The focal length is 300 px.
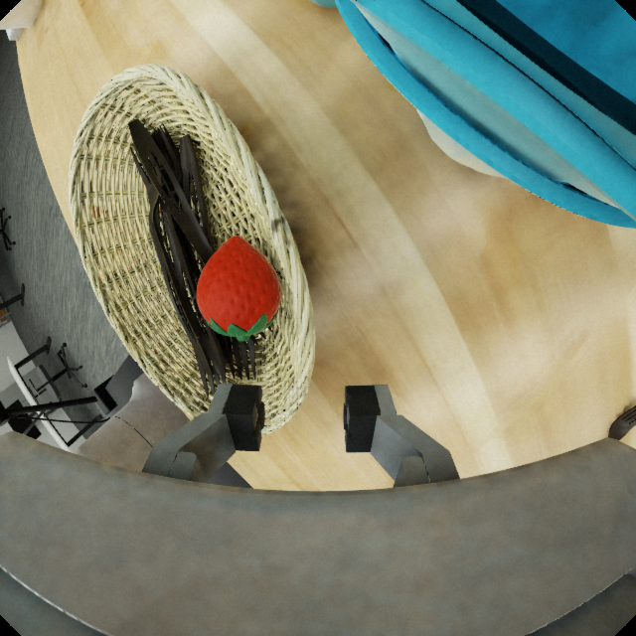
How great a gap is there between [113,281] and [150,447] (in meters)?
0.216

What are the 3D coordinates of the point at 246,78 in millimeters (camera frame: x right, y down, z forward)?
(-41, -140, 132)

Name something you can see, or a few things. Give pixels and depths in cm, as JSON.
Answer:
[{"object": "black fork", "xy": [174, 245], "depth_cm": 16.4}, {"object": "wicker basket", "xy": [192, 93], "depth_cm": 9.2}, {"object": "red strawberry", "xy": [240, 295], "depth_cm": 13.5}]

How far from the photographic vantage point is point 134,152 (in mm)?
156

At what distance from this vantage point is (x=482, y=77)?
0.011m

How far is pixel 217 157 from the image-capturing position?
151 millimetres

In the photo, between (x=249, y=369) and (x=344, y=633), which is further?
(x=249, y=369)

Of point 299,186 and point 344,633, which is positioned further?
point 299,186

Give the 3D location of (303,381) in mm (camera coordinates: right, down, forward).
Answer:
(-7, 30, 139)

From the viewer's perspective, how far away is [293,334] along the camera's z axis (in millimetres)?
165

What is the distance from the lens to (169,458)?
0.214 feet

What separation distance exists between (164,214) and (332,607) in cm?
19.4

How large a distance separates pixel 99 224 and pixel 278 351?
0.161 meters

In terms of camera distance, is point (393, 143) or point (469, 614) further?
point (393, 143)

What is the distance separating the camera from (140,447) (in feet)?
0.930

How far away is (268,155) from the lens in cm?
15.1

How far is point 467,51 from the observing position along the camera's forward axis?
0.011m

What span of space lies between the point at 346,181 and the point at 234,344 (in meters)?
0.128
